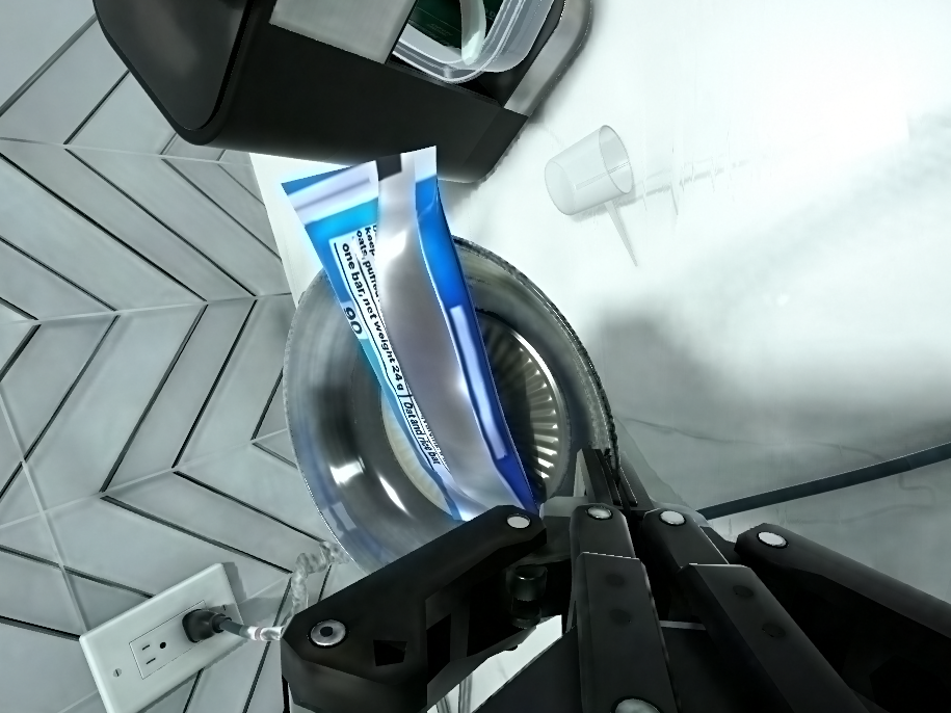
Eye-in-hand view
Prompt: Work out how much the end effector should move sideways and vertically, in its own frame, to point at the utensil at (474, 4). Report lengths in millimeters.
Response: Left 53 mm and up 196 mm

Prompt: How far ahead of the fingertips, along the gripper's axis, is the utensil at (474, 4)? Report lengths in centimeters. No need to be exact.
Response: 24 cm

